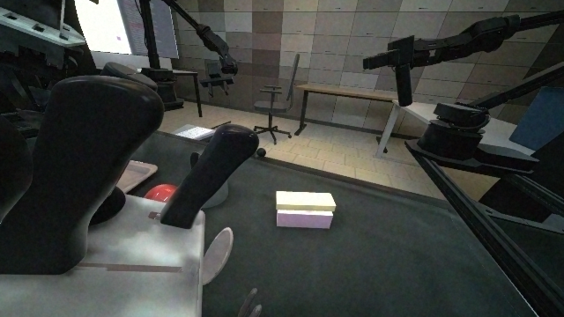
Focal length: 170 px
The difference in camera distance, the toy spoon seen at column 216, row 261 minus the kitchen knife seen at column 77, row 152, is 6.5 cm.
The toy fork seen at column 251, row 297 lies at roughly 6.7 cm from the camera.
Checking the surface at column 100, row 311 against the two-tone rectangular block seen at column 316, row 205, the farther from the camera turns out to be the two-tone rectangular block seen at column 316, row 205.
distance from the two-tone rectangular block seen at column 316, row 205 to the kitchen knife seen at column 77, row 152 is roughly 20.2 cm
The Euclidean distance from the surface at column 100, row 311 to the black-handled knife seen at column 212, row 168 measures 4.9 cm.
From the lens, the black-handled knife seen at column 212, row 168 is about 7.1 cm away.
